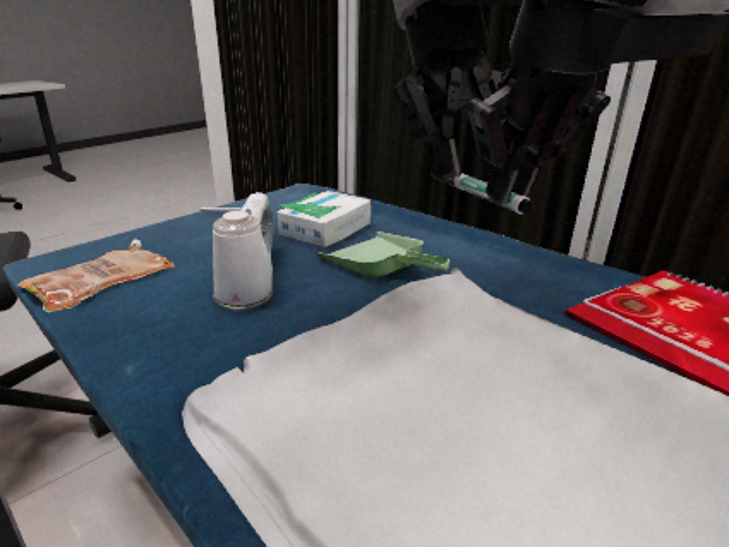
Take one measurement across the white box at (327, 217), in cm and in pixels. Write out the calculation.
Real span ≈ 15.8 cm
Endpoints: (283, 236), (371, 200)
Apparent span = sqrt((371 - 283)^2 + (236 - 200)^2) = 95 px
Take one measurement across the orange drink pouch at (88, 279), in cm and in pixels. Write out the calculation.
Real span ≈ 17.3 cm
Endpoints: (37, 296), (161, 256)
Apparent span = sqrt((161 - 37)^2 + (296 - 256)^2) = 130 px
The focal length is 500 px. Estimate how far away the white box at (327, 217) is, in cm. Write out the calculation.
Depth = focal length * real span / apparent span = 500 * 15.8 / 95 = 83.2 cm
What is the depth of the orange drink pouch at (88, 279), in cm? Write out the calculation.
Depth = focal length * real span / apparent span = 500 * 17.3 / 130 = 66.5 cm
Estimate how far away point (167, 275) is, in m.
0.701
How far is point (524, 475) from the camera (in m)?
0.358
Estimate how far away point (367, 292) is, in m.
0.631
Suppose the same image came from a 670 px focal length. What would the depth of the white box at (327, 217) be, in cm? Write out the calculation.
Depth = focal length * real span / apparent span = 670 * 15.8 / 95 = 111.4 cm
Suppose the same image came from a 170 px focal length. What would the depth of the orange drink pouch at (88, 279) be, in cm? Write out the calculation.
Depth = focal length * real span / apparent span = 170 * 17.3 / 130 = 22.6 cm
